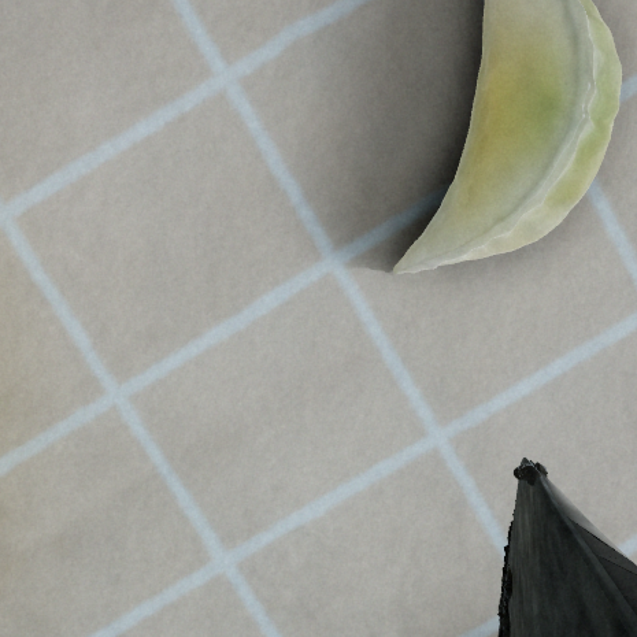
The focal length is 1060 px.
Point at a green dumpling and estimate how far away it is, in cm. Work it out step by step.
Location: (551, 151)
Endpoints: (469, 122), (601, 162)
Size in pixels = √((601 - 469)² + (162 - 122)²) = 138 px
Real size ≈ 2.3 cm
Depth = focal length · real size / size in pixels = 1060 · 2.3 / 138 = 17.7 cm
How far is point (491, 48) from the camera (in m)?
0.182
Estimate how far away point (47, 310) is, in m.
0.194
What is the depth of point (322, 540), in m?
0.204
